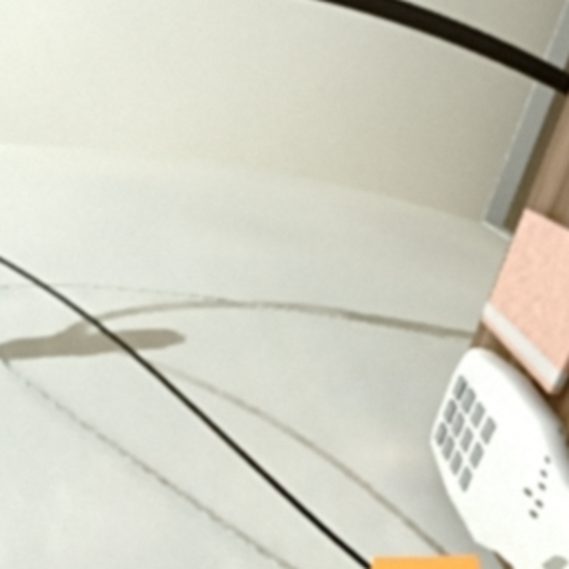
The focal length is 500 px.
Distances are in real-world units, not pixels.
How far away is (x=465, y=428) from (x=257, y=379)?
0.186 metres

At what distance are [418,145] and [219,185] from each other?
0.700m

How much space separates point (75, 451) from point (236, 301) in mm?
262

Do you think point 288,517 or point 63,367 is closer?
point 288,517

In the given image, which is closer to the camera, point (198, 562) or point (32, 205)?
point (198, 562)

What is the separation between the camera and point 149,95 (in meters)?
1.412

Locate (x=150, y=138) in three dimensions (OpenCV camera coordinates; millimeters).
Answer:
(-412, -443, 1459)

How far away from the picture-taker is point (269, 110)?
4.790ft

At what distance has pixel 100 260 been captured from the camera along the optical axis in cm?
58.8

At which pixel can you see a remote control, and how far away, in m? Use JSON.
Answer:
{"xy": [524, 517], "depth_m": 0.191}

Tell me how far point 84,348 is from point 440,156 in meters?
1.387

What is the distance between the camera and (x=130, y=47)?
1.356 m

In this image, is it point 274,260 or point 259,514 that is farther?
point 274,260

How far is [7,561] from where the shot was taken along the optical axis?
0.201 m

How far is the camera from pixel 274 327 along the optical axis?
1.625ft

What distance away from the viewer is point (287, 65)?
4.638 feet

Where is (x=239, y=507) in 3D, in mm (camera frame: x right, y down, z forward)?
(-29, 121, 264)

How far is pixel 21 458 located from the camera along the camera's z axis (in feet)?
0.888
